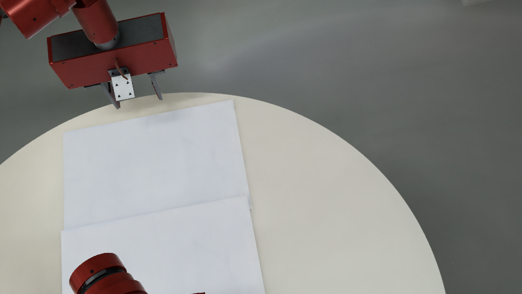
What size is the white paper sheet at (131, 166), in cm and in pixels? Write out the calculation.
Actual span ≈ 29.1 cm
Opposite edges: (63, 174), (242, 154)
Span in the image = √((242 - 63)² + (174 - 154)²) = 180 px
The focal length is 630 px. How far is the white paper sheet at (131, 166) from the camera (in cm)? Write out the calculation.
Depth = focal length × actual span / span in the image = 630 × 29.1 / 180 = 101.8 cm
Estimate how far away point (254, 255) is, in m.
0.899
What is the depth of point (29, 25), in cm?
68.4
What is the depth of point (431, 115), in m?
1.765
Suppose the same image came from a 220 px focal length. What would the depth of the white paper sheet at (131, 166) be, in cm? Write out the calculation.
Depth = focal length × actual span / span in the image = 220 × 29.1 / 180 = 35.6 cm
